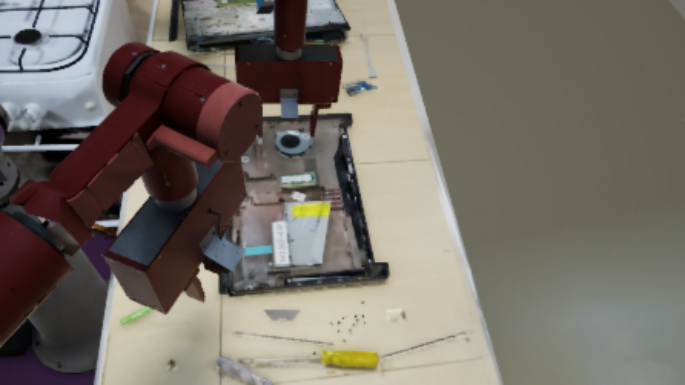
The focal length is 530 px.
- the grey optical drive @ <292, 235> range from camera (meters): 0.878
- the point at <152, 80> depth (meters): 0.355
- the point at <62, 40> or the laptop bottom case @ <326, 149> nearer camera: laptop bottom case @ <326, 149>
